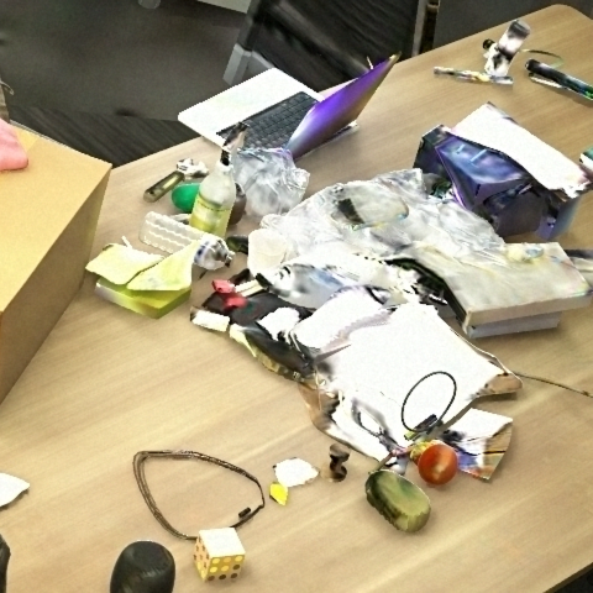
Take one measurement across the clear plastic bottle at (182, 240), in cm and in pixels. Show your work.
True size ≈ 16.4 cm
Edge pixels: (140, 224), (226, 258)
Size in pixels = √((226 − 140)² + (258 − 224)²) = 92 px
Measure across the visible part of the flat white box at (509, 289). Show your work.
True size ≈ 27.0 cm
Edge pixels: (443, 298), (585, 279)
Size in pixels = √((585 − 443)² + (298 − 279)²) = 143 px
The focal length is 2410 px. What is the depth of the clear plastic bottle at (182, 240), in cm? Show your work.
Distance from the camera = focal length × true size / size in pixels = 2410 × 16.4 / 92 = 429.6 cm
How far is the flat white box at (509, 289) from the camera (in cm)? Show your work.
Distance from the camera = focal length × true size / size in pixels = 2410 × 27.0 / 143 = 455.0 cm
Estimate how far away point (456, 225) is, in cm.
439.7
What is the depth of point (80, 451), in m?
3.870
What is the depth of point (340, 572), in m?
3.765
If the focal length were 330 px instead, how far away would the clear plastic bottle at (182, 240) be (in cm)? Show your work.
Distance from the camera = focal length × true size / size in pixels = 330 × 16.4 / 92 = 58.8 cm
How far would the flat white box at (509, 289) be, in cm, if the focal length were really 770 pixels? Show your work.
Distance from the camera = focal length × true size / size in pixels = 770 × 27.0 / 143 = 145.4 cm
